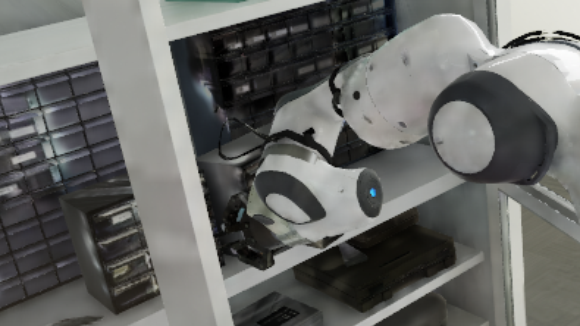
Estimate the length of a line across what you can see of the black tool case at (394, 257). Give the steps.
Real size ≈ 32.6 cm
Edge pixels: (322, 292), (443, 234)
Size in pixels = sqrt((443 - 322)^2 + (292 - 234)^2) = 134 px
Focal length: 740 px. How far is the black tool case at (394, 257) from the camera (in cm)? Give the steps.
Distance from the camera = focal length * real size / size in pixels = 740 * 32.6 / 134 = 180.0 cm
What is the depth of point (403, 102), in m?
0.774
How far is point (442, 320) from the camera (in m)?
1.847
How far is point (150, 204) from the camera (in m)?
0.609
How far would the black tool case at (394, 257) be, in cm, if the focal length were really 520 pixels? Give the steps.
Distance from the camera = focal length * real size / size in pixels = 520 * 32.6 / 134 = 126.5 cm
